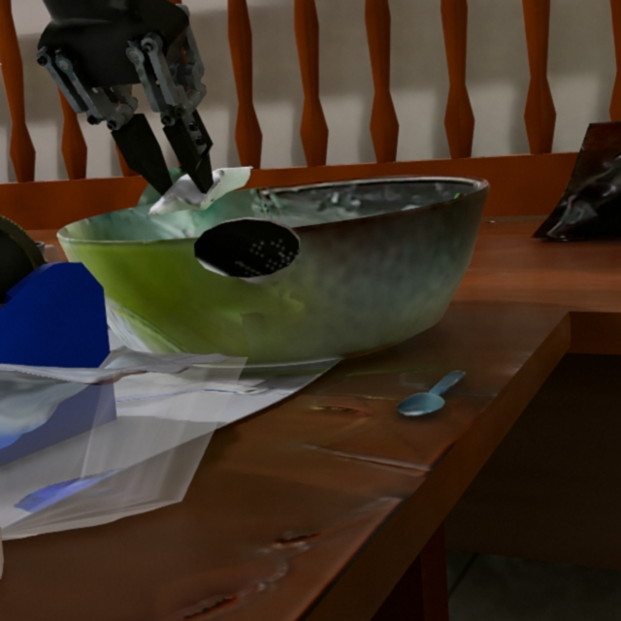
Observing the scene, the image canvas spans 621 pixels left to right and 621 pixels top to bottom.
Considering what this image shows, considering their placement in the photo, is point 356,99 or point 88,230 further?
point 356,99

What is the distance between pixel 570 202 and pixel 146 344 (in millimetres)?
645

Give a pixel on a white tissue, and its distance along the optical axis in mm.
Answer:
(195,200), 611 mm

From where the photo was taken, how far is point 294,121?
5.308ft

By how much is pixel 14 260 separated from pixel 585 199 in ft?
2.54

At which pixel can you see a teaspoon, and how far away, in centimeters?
(431, 402), 47.1 centimeters

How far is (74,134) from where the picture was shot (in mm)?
1649

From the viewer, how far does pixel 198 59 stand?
56.8 cm

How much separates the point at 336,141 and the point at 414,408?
117.0 centimetres

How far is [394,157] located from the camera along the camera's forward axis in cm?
142.7

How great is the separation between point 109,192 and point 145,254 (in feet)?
3.70

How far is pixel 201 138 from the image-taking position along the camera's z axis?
0.59 meters

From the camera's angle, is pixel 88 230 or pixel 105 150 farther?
pixel 105 150

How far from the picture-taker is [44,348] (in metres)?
0.45

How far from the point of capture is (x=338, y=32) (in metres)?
1.56

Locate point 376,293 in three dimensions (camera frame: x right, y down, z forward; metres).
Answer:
(0.036, -0.009, 0.551)

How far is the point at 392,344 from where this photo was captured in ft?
1.99

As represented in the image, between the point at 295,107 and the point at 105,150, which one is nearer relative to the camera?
the point at 295,107

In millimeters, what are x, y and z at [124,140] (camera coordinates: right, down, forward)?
(-111, -101, 601)
